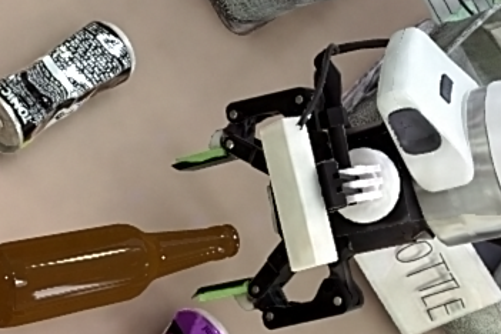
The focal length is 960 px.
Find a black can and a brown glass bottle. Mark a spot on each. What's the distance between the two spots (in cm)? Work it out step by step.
Black can: at (12, 109), depth ~ 61.7 cm
Brown glass bottle: at (74, 271), depth ~ 61.7 cm
Gap across the image ~ 11.3 cm
Depth gap = 61.7 - 61.7 = 0.0 cm
Total distance = sqrt(gap across the image**2 + depth gap**2) = sqrt(11.3**2 + 0.0**2) = 11.3 cm
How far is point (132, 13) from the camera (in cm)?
76.3
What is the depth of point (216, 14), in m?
0.823
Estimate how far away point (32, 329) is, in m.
0.643
